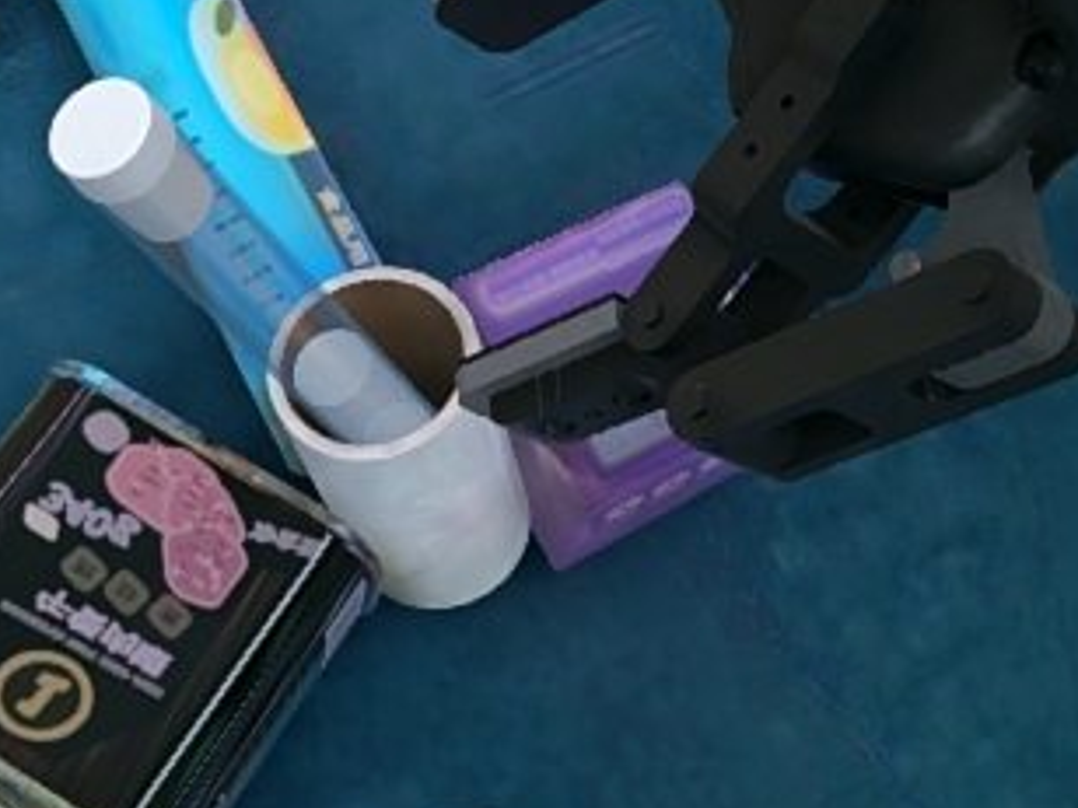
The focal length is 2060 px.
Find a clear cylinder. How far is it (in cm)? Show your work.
Position in the image: (243, 271)
Endpoints: (233, 338), (304, 267)
Size in the image = √((304 − 233)² + (338 − 267)²) = 100 px
Actual size ≈ 2.0 cm
Distance = focal length × actual size ÷ size in the image = 2060 × 2.0 ÷ 100 = 41.2 cm
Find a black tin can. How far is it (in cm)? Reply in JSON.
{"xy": [124, 568], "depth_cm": 46.9}
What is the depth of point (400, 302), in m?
0.46
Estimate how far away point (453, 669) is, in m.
0.52
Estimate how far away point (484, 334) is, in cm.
51.1
